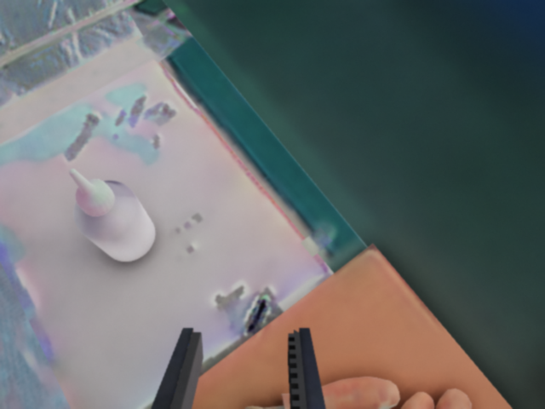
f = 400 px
**Question:** Work out how much the end effector should move sideways and vertically to point at the white glue bottle located at (116, 236).
**Answer:** 7.2 centimeters to the left, 0.7 centimeters up

**Question:** Am I, at my fingertips, closer than 50 centimeters to the spot at pixel (290, 64)?
**Answer:** yes

**Question:** Straight-line distance, gripper fingertips to the spot at pixel (438, 146)?
**Answer:** 22.9 centimeters

**Question:** The spot at pixel (504, 102) - right of the hand or not?
**Answer:** yes

